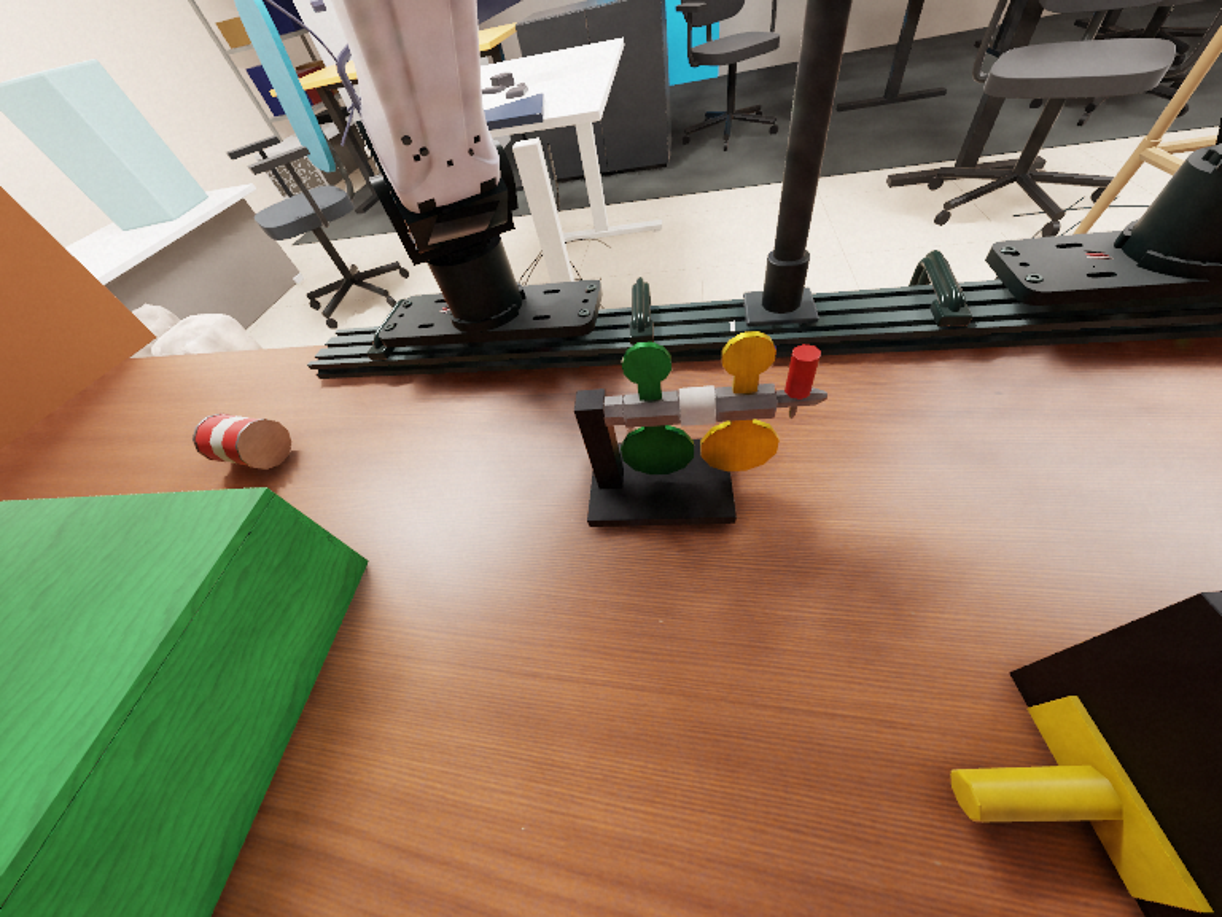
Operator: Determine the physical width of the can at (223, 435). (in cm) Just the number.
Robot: 3.8
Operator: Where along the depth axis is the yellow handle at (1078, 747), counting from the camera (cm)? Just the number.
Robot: 15.7
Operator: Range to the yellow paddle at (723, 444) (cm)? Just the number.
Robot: 24.8
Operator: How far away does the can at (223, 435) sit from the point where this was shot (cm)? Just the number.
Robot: 33.9
